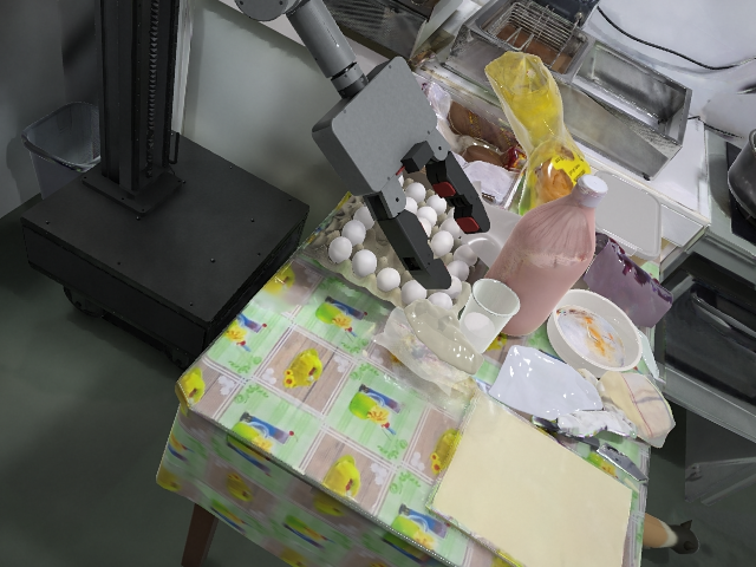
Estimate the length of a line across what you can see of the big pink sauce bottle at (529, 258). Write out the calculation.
Actual size ≈ 12.7 cm
Endpoints: (505, 242), (571, 286)
Size in pixels = sqrt((571 - 505)^2 + (286 - 242)^2) = 79 px
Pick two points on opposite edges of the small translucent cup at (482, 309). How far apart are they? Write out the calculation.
Actual size ≈ 7.2 cm
Endpoints: (469, 299), (503, 327)
Size in pixels = sqrt((503 - 469)^2 + (327 - 299)^2) = 44 px
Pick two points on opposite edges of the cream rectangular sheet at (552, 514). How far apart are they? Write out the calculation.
Actual size ≈ 27.6 cm
Endpoints: (455, 452), (622, 558)
Size in pixels = sqrt((622 - 455)^2 + (558 - 452)^2) = 198 px
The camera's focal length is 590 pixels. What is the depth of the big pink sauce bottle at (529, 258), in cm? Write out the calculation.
Depth = focal length * actual size / size in pixels = 590 * 12.7 / 79 = 94.8 cm
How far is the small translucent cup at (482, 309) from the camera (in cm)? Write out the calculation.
Depth = focal length * actual size / size in pixels = 590 * 7.2 / 44 = 96.5 cm
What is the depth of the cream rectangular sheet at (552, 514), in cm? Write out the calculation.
Depth = focal length * actual size / size in pixels = 590 * 27.6 / 198 = 82.2 cm
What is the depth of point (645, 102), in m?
1.56
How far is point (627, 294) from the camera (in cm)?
113.2
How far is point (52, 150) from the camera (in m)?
1.74
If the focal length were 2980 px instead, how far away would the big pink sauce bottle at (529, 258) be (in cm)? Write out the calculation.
Depth = focal length * actual size / size in pixels = 2980 * 12.7 / 79 = 479.1 cm
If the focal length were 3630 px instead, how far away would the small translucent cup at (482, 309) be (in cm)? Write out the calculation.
Depth = focal length * actual size / size in pixels = 3630 * 7.2 / 44 = 594.0 cm
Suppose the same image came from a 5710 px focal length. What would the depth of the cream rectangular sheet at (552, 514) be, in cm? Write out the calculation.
Depth = focal length * actual size / size in pixels = 5710 * 27.6 / 198 = 795.9 cm
